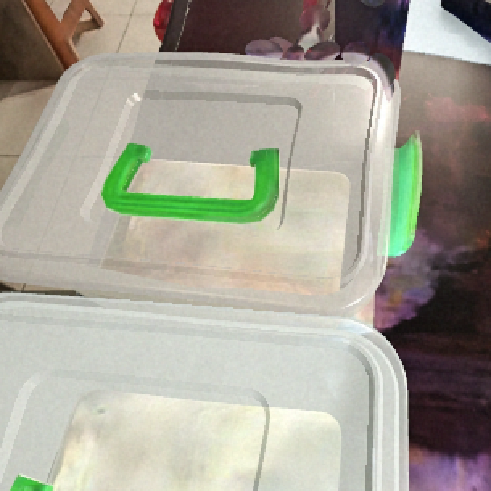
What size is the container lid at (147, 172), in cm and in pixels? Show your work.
True size ≈ 23.6 cm
Edges: (16, 162), (391, 192)
Apparent size = sqrt((391 - 16)^2 + (192 - 162)^2) = 376 px
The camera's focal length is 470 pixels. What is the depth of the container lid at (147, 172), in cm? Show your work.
Distance from the camera = focal length * true size / apparent size = 470 * 23.6 / 376 = 29.5 cm
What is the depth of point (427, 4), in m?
0.559
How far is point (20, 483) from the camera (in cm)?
21.3
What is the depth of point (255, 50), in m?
0.341
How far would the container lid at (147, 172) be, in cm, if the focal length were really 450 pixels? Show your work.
Distance from the camera = focal length * true size / apparent size = 450 * 23.6 / 376 = 28.2 cm
